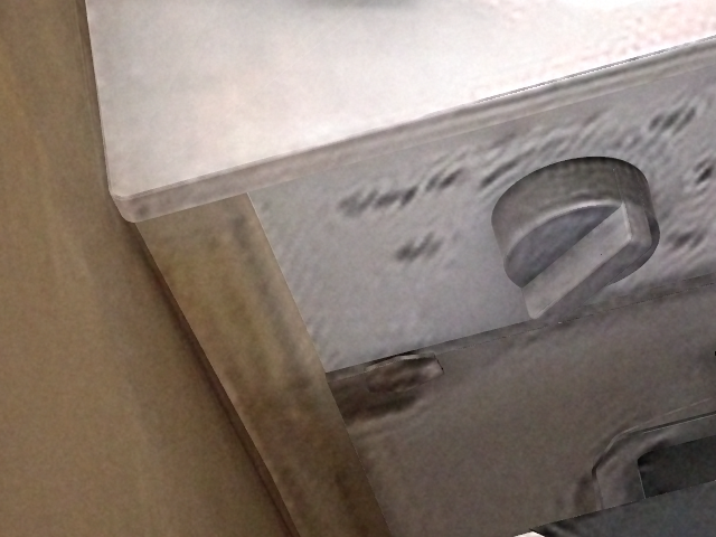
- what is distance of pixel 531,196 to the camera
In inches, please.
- 22.4 inches.
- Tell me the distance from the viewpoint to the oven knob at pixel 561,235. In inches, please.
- 22.5 inches.
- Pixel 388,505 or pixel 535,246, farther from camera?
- Pixel 388,505.
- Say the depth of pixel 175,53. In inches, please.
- 21.9 inches.
